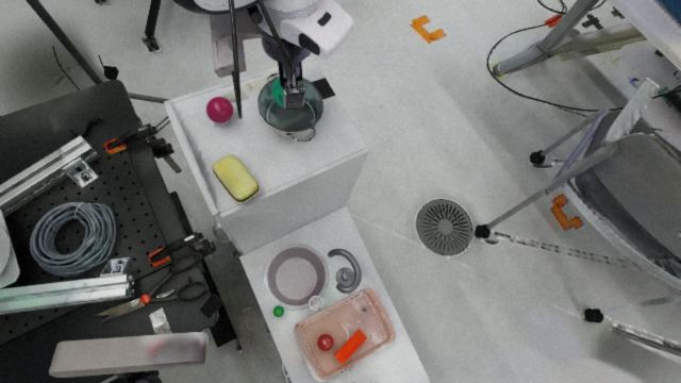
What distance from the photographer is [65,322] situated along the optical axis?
72.2cm

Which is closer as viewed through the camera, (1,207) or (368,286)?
(1,207)

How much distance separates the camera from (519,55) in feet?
6.443

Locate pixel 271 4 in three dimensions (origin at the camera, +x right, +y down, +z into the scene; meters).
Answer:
(-0.079, -0.215, 0.451)

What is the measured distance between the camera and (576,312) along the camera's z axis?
5.191ft

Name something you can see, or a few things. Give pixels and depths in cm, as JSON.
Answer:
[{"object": "pink tray", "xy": [309, 332], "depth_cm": 96.4}, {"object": "scissors", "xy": [136, 302], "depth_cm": 73.9}, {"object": "grey cable", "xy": [46, 222], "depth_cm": 73.8}, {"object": "grey chair", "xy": [625, 159], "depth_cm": 106.0}]

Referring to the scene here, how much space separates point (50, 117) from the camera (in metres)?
0.854

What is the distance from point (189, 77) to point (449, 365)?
1603 mm

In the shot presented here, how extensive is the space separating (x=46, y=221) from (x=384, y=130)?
4.307 ft

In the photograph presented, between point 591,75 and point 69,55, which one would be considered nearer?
point 69,55

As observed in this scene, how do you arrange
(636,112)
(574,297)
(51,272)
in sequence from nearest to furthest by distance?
(51,272) → (636,112) → (574,297)

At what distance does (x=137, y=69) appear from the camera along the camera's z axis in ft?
5.644

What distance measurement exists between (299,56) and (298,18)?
0.081m

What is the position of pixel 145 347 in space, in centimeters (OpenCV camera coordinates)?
(-23.5, 18.8, 47.1)

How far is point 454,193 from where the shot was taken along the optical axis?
169.7 cm

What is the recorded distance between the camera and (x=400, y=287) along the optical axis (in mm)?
1534

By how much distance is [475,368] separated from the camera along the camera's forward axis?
4.809 feet

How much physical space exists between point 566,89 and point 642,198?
3.443 feet
